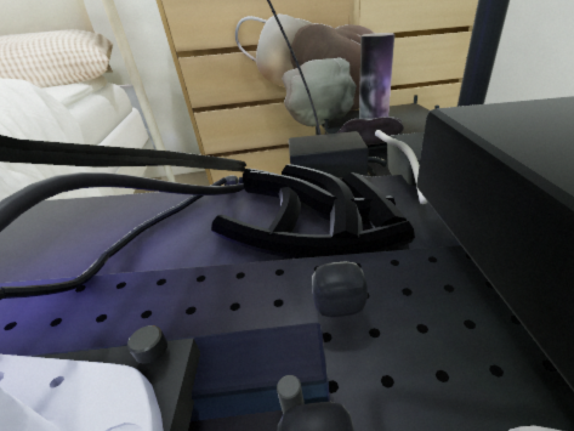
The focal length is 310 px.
**Estimate depth: the spot at pixel column 282, row 358. Reply in plain English.**
0.123 metres, roughly.

**From the camera's point of view, is the bag at column 277, row 62 or the spot at pixel column 272, row 350 farther away? Reply in plain English.**
The more distant is the bag at column 277, row 62.

**I want the depth gap: how far behind the spot at pixel column 427, row 193 is the spot at pixel column 172, row 22? Reply in plain English.**
It's 1.190 metres farther away.

**Need the farther of the spot at pixel column 160, row 283 and the spot at pixel column 205, row 94 from the camera. Reply in plain English.**
The more distant is the spot at pixel column 205, row 94.

**Give me the direct distance from the spot at pixel column 172, row 22 to the bag at column 277, row 62. Reply in plain English.**
Around 0.448 metres.

**Measure the spot at pixel column 334, row 103 to the spot at pixel column 160, row 283, straight line. Reply in plain English.**
That's roughly 1.325 metres.

**is the spot at pixel column 334, row 103 further away than 0.77 metres from cam
Answer yes or no.**
Yes

**Distance, the spot at pixel column 427, row 193 to the spot at pixel column 205, row 94? Reply in plain English.**
About 1.523 metres apart.

